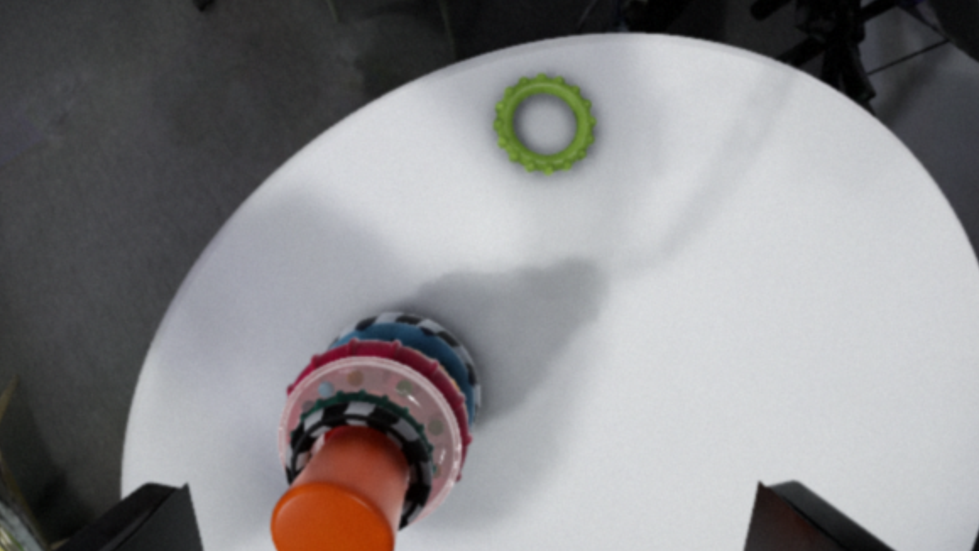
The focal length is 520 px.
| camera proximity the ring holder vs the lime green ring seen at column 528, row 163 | The ring holder. |
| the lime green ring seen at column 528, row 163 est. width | 6 cm. |
